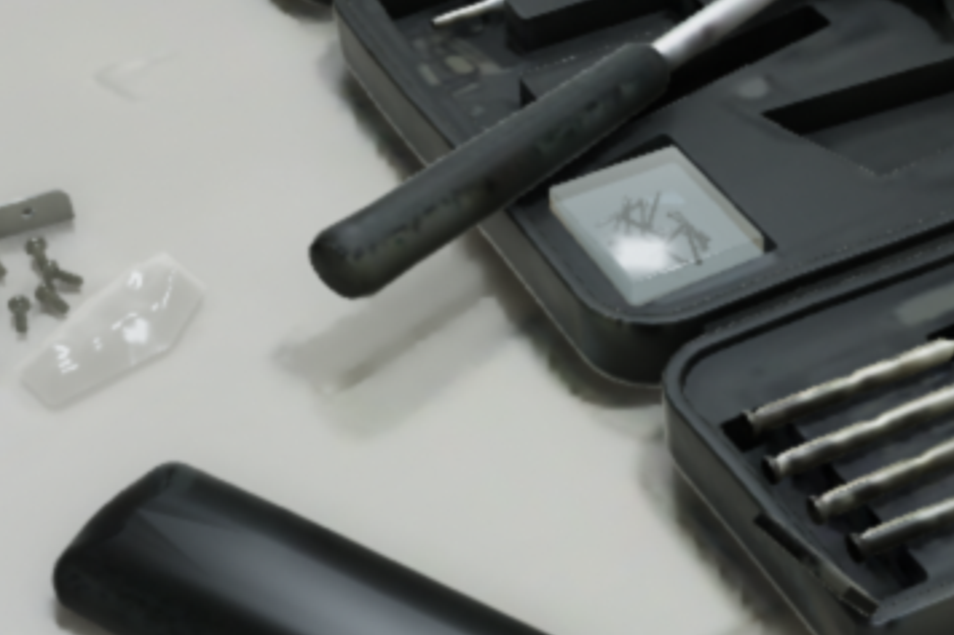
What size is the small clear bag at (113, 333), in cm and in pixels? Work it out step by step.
Physical size ≈ 5.9 cm
Endpoints: (38, 393), (190, 273)
Size in the image = √((190 − 38)² + (393 − 273)²) = 194 px
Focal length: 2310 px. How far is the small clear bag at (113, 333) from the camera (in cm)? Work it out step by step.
Depth = focal length × physical size ÷ size in the image = 2310 × 5.9 ÷ 194 = 70.3 cm
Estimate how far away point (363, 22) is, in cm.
75.0
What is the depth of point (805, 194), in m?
0.66
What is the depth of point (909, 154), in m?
0.69
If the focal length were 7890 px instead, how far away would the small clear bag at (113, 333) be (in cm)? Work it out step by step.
Depth = focal length × physical size ÷ size in the image = 7890 × 5.9 ÷ 194 = 240.0 cm
